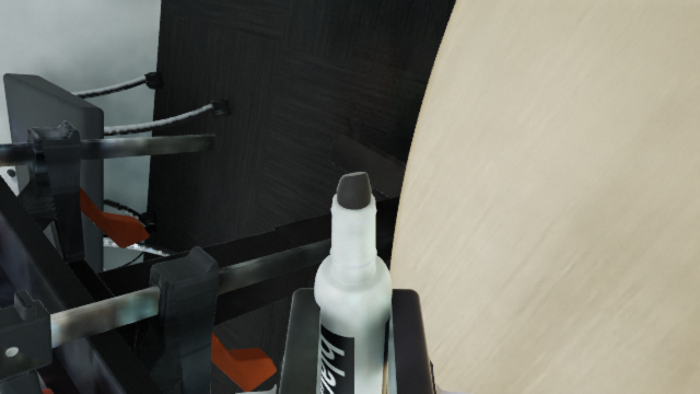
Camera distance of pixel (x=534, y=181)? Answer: About 6.9 in from the camera.
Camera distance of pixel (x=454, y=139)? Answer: About 7.6 in from the camera.
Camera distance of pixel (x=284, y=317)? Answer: About 52.5 in from the camera.
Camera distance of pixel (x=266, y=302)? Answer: About 20.2 in from the camera.
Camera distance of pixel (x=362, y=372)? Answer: About 4.2 in from the camera.
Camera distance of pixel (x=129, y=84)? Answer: About 58.5 in from the camera.
